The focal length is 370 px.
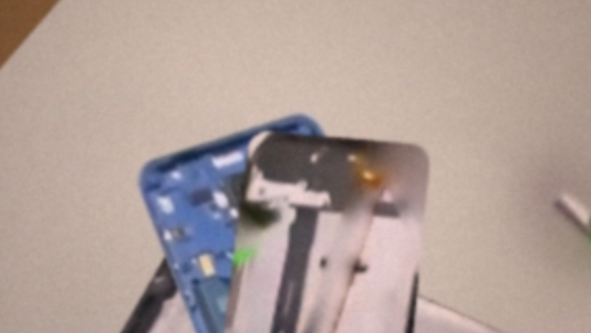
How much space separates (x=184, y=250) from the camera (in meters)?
0.147

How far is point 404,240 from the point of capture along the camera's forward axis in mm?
144

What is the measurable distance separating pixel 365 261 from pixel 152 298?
9.1 centimetres

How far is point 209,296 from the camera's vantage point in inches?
5.72

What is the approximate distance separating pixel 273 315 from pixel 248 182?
52mm

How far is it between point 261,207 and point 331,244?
31mm

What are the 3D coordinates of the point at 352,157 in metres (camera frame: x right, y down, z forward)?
(0.022, -0.003, 0.147)

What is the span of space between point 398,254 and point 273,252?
0.159 feet

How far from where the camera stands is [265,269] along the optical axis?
0.461 ft

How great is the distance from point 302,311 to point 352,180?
0.054 meters

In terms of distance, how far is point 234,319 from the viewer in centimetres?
13.8

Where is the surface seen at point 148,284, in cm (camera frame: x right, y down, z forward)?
(-6.3, 5.1, 15.4)

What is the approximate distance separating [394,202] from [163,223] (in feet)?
0.303

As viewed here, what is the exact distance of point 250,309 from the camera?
13.8 cm

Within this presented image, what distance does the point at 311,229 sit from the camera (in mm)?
143

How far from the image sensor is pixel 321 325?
139 millimetres

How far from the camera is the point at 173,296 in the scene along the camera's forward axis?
15.3 cm

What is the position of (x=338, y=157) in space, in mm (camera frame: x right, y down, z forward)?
(16, -3, 147)
